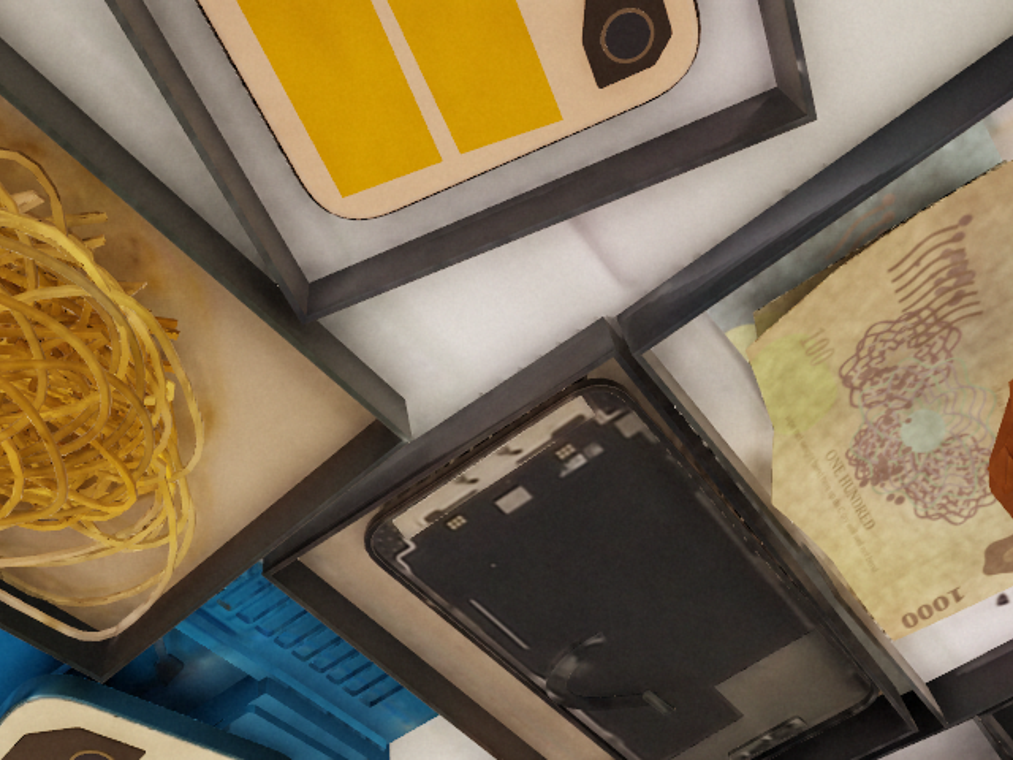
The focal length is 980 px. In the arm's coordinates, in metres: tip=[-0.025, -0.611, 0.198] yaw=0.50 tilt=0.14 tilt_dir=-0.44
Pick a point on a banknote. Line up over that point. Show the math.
Banknote: at (910, 372)
Spot straight below the gripper: (409, 6)
Gap right in the image ≈ 0.107 m
Gap up in the image ≈ -0.082 m
Image right, in the arm's axes = (cos(yaw), sin(yaw)) = (cos(0.50), sin(0.50)) = (0.878, 0.479)
Image up, in the arm's axes = (-sin(yaw), cos(yaw)) = (-0.479, 0.878)
Move = gap right · image right + gap up · image up = 0.107 · (0.878, 0.479) + (-0.082) · (-0.479, 0.878) = (0.133, -0.021) m
Target = tip + move = (-0.025, -0.611) + (0.133, -0.021) = (0.108, -0.632) m
Length of the move = √(0.133² + (-0.021)²) = 0.135 m
Lined up before the move (within 0.02 m)? 0.135 ≥ 0.02, so no
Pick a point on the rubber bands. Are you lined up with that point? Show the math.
Rubber bands: at (38, 423)
Spot straight below the gripper: (409, 6)
Gap right in the image ≈ -0.072 m
Gap up in the image ≈ -0.067 m
Image right, in the arm's axes = (cos(yaw), sin(yaw)) = (cos(0.50), sin(0.50)) = (0.878, 0.479)
Image up, in the arm's axes = (-sin(yaw), cos(yaw)) = (-0.479, 0.878)
Move = gap right · image right + gap up · image up = -0.072 · (0.878, 0.479) + (-0.067) · (-0.479, 0.878) = (-0.031, -0.093) m
Target = tip + move = (-0.025, -0.611) + (-0.031, -0.093) = (-0.056, -0.704) m
Length of the move = √((-0.031)² + (-0.093)²) = 0.098 m
Lined up (within 0.02 m)? 0.098 ≥ 0.02, so no
